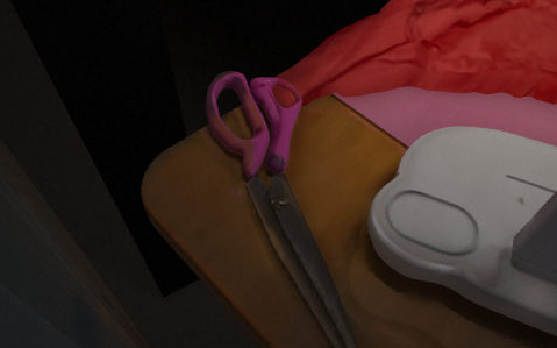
Question: I'd like to know which is nearer the camera: the pink handled scissors located at column 293, row 255 or the surface at column 129, row 184.
Answer: the pink handled scissors located at column 293, row 255

Question: distance camera the surface at column 331, row 92
Use m.
Answer: 0.331 meters

Question: Which is the closer of the two, the surface at column 405, row 78 or the surface at column 62, row 12?
Answer: the surface at column 405, row 78

Question: Compute the depth of the surface at column 291, row 227 in camera coordinates. Use m.
Answer: 0.245 meters

Question: How far do you reckon the pink handled scissors located at column 293, row 255 is from the surface at column 129, row 184 (m)?
Answer: 0.476 meters

Question: Depth estimate for the surface at column 252, row 167, please. Use m.
Answer: 0.266 meters

